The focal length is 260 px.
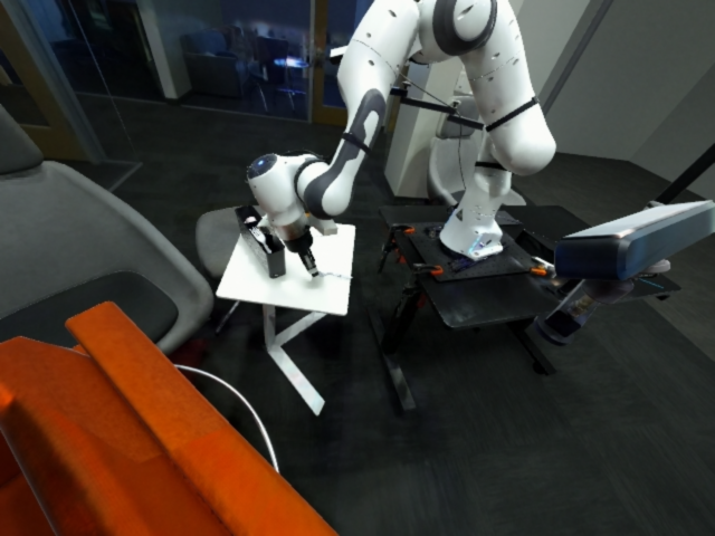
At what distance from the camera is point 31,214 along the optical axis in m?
0.87

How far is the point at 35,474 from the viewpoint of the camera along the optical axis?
1.128 feet

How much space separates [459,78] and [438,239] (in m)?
1.66

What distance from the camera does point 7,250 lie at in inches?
33.75

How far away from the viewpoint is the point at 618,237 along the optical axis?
0.495ft

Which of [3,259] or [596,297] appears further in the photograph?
[3,259]

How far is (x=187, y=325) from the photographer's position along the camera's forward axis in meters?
0.91

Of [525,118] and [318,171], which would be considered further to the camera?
[525,118]

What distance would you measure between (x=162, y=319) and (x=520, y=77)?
1.23 metres

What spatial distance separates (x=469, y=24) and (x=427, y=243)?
1.928 feet

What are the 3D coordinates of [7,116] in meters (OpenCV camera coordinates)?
(-1.032, -0.446, 0.758)

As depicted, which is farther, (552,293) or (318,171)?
(552,293)

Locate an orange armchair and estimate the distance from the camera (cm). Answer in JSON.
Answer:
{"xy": [229, 466], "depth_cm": 40.1}

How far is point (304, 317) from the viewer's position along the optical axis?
58.48 inches

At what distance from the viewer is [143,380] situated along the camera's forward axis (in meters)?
0.47

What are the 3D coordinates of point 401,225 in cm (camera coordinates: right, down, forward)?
(15.7, -15.3, 91.8)

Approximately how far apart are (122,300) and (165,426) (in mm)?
780

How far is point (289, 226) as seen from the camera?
59.1 centimetres
